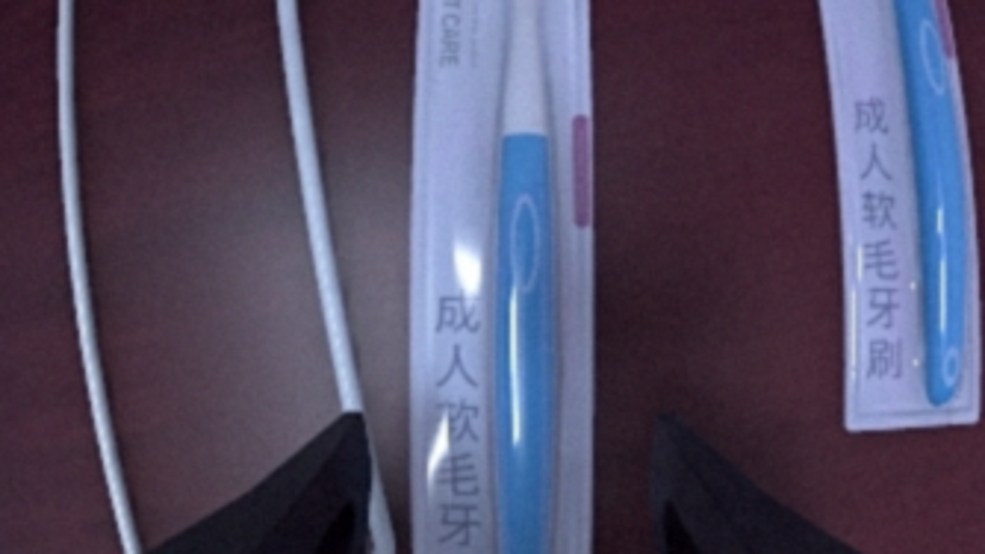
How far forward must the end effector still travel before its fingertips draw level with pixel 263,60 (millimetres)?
~79 millimetres.

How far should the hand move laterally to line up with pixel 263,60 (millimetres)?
Left by 60 millimetres.

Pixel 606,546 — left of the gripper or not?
No.

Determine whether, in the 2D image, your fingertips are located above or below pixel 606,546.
Above.

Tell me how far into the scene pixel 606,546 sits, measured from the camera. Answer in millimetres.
~159 millimetres.

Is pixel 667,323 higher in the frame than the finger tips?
Yes.

